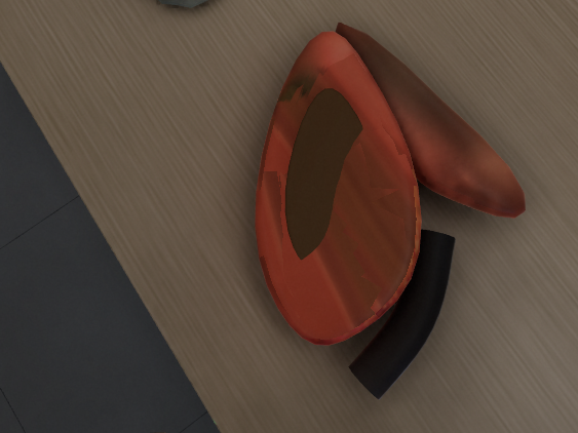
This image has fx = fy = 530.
After a 6 cm push forward along its pointing axis, is the end effector still shy of the spot at (532, 206)?
yes
Tell me the distance from the camera to the spot at (556, 316).
24.2 cm
How far forward is the spot at (227, 102), measured from the fingertips along where the gripper points?
15.3 cm
How far across, left or right, is the spot at (532, 206) from the jaws?
right by 9.2 cm
Is the tool tip left of the spot at (556, 316)?
yes
Vertical misalignment, gripper frame, to the spot at (227, 102): how much and which way?
up by 5.8 cm
